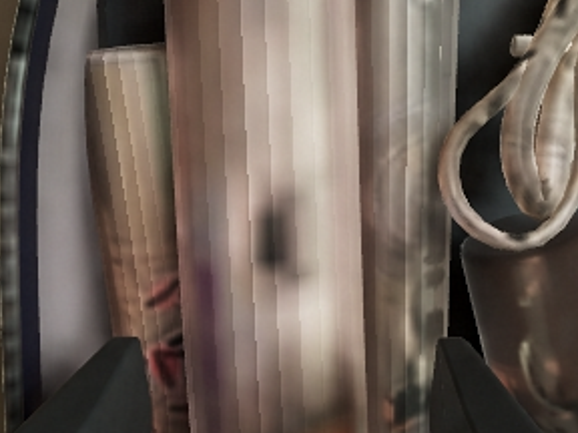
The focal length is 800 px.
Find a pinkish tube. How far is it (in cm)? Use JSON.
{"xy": [287, 329], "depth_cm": 9.3}
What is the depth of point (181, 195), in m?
0.096
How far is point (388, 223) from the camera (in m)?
0.104
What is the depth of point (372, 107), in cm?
10.2
